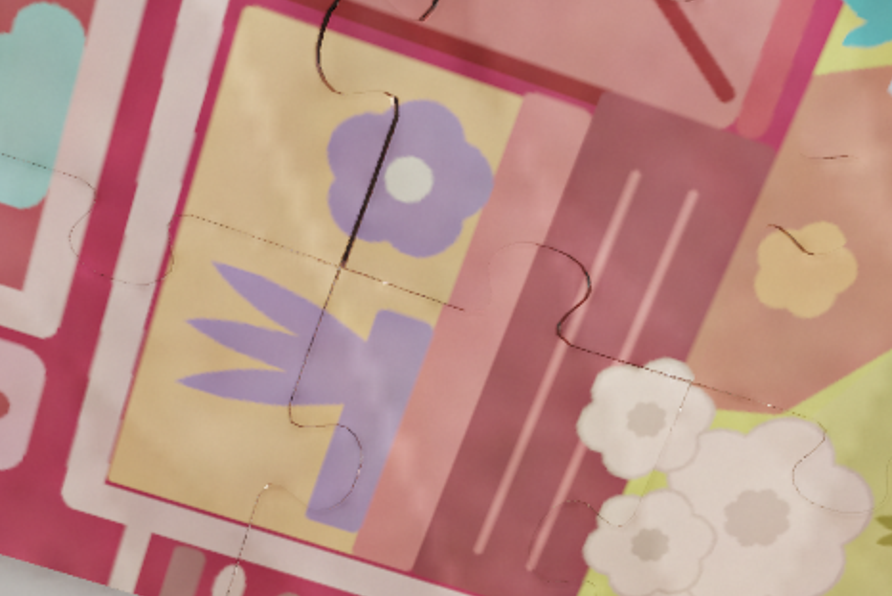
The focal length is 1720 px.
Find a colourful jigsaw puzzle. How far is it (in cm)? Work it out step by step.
Position in the image: (651, 194)
Edges: (329, 20), (869, 201)
Apparent size = √((869 − 329)² + (201 − 20)²) = 570 px
Physical size ≈ 6.4 cm
Depth = focal length × physical size ÷ apparent size = 1720 × 6.4 ÷ 570 = 19.3 cm
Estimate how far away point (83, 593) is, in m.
0.22
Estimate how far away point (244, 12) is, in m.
0.19
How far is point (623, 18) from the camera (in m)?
0.19
